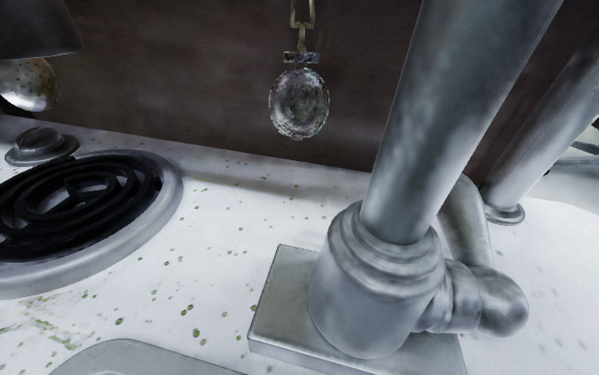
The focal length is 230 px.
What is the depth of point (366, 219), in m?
0.07
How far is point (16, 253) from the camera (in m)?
0.12
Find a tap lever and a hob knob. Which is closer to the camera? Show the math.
Tap lever: at (481, 290), depth ≈ 8.1 cm
Hob knob: at (51, 138), depth ≈ 21.9 cm
Compare the depths: 8.1 < 21.9
Closer: tap lever
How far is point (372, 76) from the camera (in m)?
0.17
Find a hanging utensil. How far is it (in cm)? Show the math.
Location: (304, 118)
Edge pixels: (268, 103), (329, 103)
Span in pixels = 329 − 268 = 61 px
Actual span ≈ 3.6 cm
Distance from the camera = focal length × actual span ÷ span in pixels = 230 × 3.6 ÷ 61 = 13.6 cm
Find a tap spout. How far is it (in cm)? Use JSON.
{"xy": [435, 77], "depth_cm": 3.9}
